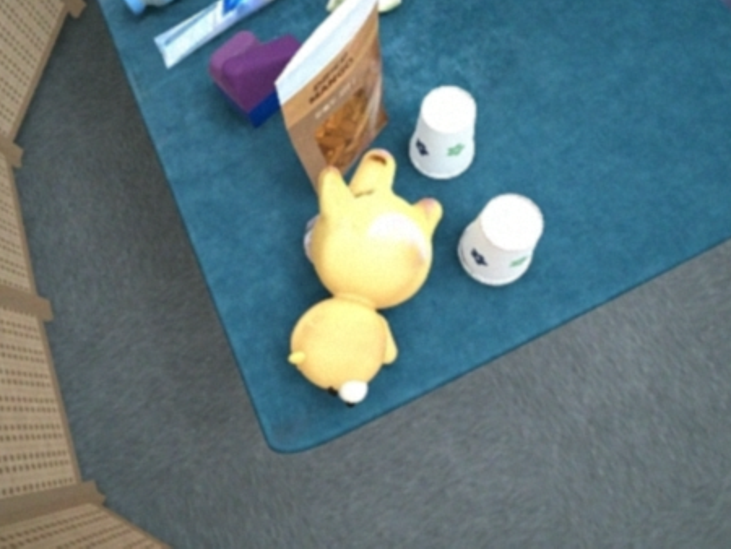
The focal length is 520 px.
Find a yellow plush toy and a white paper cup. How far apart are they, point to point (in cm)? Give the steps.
Yellow plush toy: pixel (374, 229), depth ≈ 47.2 cm
White paper cup: pixel (450, 127), depth ≈ 53.0 cm
Difference in the image plane ≈ 13.3 cm
Depth difference = 53.0 - 47.2 = 5.8 cm
Total distance = sqrt(difference in the image plane^2 + depth difference^2) = sqrt(13.3^2 + 5.8^2) = 14.5 cm
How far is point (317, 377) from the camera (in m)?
0.47
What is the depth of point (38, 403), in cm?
118.4
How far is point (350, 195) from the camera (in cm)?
49.3
